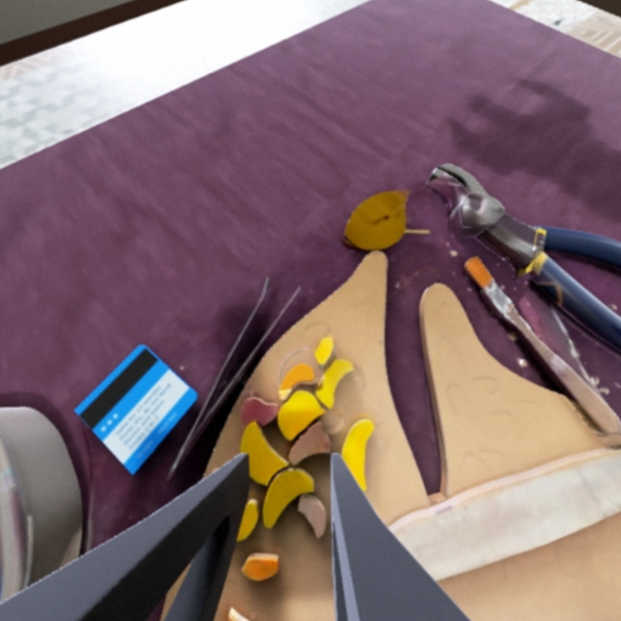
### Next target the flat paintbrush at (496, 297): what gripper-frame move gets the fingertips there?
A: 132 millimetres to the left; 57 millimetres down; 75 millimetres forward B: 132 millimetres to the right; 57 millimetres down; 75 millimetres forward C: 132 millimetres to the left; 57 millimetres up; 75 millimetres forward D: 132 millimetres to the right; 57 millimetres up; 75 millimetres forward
D

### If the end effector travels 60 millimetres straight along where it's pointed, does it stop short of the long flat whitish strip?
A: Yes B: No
B

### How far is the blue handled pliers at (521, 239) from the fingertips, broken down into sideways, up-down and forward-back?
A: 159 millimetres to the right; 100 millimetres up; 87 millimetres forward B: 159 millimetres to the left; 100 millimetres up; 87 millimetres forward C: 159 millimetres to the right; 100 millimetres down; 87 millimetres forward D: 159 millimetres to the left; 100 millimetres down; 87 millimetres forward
A

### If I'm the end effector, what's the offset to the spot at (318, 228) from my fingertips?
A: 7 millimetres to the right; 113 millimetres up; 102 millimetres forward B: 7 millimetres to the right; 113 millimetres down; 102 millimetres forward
A

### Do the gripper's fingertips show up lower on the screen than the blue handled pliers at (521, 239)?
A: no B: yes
B

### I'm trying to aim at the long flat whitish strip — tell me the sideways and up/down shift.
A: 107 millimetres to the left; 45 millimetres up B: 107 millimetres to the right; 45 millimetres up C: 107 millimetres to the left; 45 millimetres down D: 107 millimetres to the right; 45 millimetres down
D

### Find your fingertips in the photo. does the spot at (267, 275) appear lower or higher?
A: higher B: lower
A

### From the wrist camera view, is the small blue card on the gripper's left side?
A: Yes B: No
A

